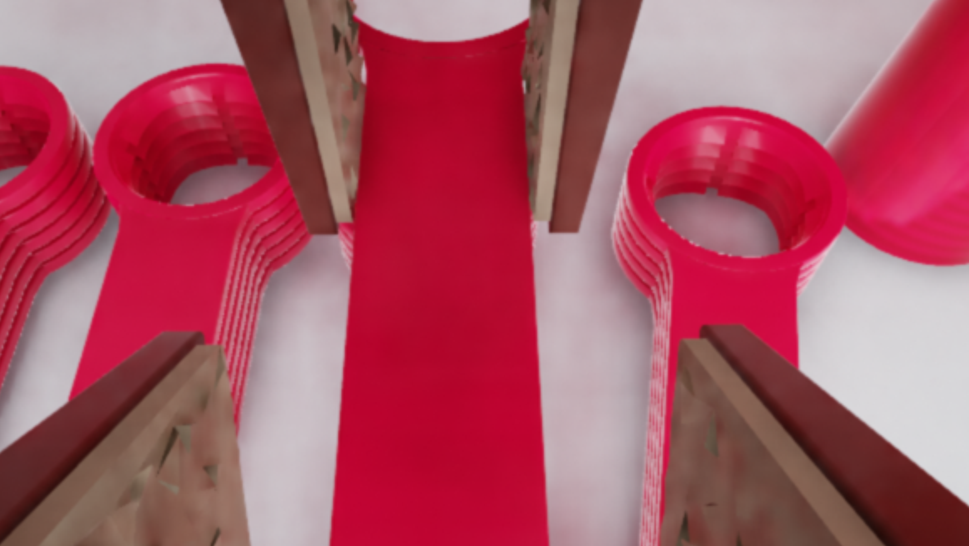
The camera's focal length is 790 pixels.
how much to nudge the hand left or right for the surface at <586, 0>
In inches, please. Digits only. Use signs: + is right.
0.4
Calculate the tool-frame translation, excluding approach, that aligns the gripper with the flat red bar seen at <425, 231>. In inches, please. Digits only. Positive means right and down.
[-0.1, -0.6]
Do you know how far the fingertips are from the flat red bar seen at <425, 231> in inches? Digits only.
1.3
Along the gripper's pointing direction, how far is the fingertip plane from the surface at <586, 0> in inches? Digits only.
0.5
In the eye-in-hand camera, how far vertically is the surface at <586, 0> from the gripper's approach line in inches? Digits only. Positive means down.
-1.5
